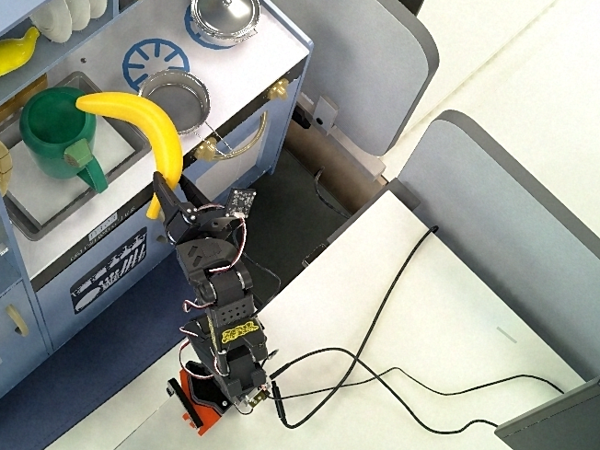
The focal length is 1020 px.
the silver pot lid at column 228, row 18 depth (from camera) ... 1.43 m
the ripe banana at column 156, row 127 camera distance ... 1.20 m
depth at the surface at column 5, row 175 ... 1.14 m
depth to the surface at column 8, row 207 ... 1.38 m
